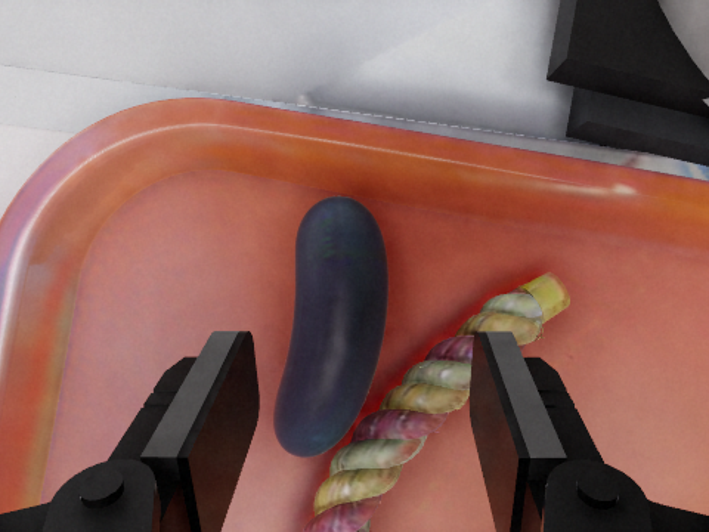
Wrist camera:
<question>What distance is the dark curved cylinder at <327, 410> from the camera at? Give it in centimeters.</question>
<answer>14.5 centimeters</answer>
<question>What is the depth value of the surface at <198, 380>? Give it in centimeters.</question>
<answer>9.5 centimeters</answer>
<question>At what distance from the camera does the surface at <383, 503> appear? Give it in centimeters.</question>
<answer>16.8 centimeters</answer>
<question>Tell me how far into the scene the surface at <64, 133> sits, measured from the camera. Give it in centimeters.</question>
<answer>17.9 centimeters</answer>
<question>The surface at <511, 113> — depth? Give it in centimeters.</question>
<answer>19.0 centimeters</answer>
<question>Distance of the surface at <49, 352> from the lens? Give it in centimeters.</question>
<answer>16.5 centimeters</answer>
